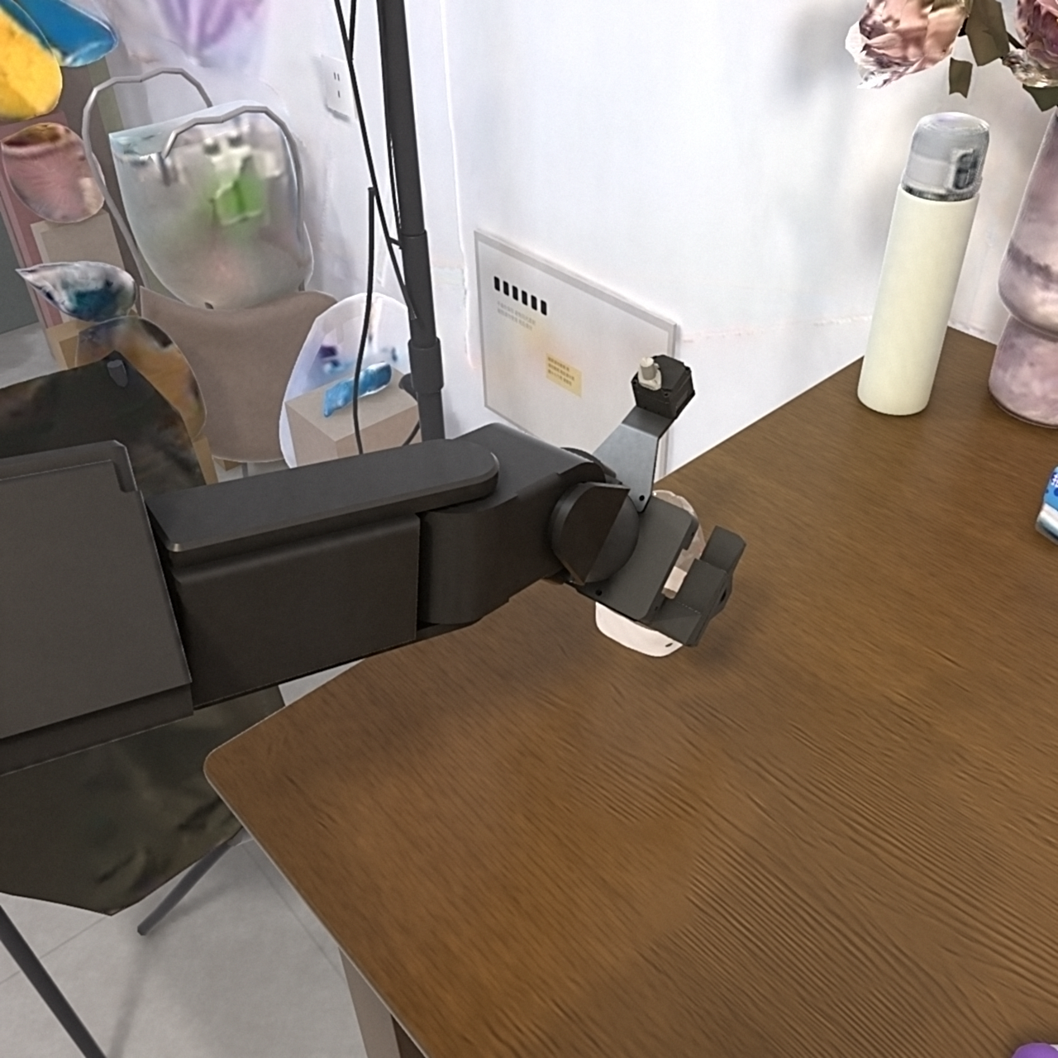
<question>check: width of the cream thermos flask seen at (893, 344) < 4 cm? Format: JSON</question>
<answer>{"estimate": false}</answer>
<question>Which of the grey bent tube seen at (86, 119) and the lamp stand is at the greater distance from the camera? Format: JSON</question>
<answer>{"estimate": "grey bent tube"}</answer>
